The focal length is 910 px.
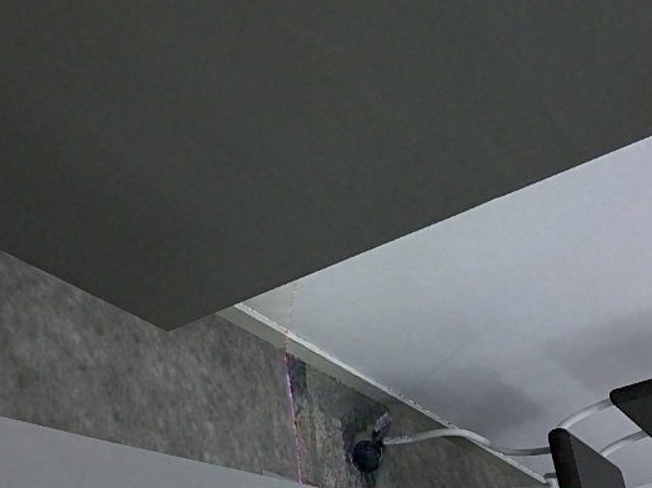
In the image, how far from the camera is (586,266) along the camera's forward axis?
189.6cm

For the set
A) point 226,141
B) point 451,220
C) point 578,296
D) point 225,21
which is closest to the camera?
point 225,21

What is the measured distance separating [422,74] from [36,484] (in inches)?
36.75

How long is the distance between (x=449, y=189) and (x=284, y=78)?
37.1 centimetres

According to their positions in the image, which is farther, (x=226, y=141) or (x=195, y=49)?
(x=226, y=141)

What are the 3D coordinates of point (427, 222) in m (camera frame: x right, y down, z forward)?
(0.166, -0.034, 1.491)

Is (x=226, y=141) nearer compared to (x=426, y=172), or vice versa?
(x=226, y=141)

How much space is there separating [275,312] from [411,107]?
0.803 meters

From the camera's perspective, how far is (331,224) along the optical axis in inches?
57.71

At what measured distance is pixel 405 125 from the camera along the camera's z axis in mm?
1270

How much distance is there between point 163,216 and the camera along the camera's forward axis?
140.0 centimetres

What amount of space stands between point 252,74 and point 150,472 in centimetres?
82.3

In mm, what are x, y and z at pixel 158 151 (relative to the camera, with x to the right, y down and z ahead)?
(-233, -128, 1264)

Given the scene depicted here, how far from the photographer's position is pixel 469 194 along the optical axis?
1.432 metres

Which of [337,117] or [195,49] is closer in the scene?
[195,49]

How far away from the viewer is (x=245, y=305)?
189.5 centimetres

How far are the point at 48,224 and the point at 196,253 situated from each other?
246 mm

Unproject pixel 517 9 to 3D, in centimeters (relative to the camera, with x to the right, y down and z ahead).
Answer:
(22.8, -28.0, 110.4)

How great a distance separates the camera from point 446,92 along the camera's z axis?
1220 millimetres

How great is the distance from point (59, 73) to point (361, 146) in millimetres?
426

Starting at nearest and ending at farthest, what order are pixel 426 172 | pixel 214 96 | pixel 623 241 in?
pixel 214 96
pixel 426 172
pixel 623 241

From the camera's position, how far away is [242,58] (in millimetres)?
1125

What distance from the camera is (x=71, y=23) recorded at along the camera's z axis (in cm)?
104.8
